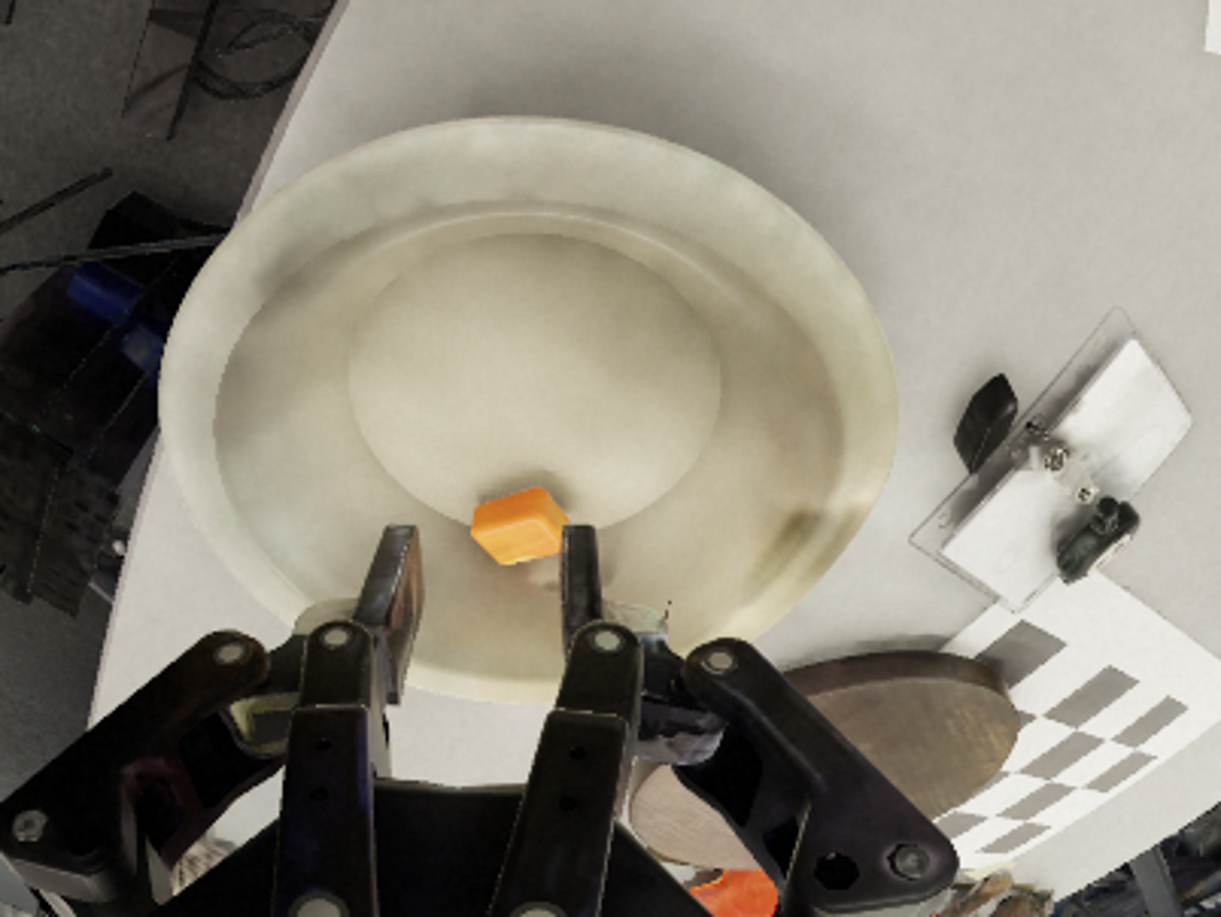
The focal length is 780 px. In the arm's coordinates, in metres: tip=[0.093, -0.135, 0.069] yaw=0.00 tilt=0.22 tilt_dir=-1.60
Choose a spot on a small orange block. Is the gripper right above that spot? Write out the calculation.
Small orange block: at (523, 526)
Going straight down, the gripper lands at: (497, 467)
Gap right in the picture ≈ 0.007 m
Gap up in the picture ≈ -0.009 m
Picture right, in the arm's axes = (cos(yaw), sin(yaw)) = (cos(0.00), sin(0.00)) = (1.000, 0.000)
Picture up, in the arm's axes = (-sin(yaw), cos(yaw)) = (0.000, 1.000)
Move = gap right × picture right + gap up × picture up = 0.007 × (1.000, 0.000) + (-0.009) × (0.000, 1.000) = (0.007, -0.009) m
Target = tip + move = (0.093, -0.135) + (0.007, -0.009) = (0.100, -0.144) m
Distance to move = √(0.007² + (-0.009)²) = 0.011 m
Lined up (within 0.02 m)? 0.011 < 0.02, so yes
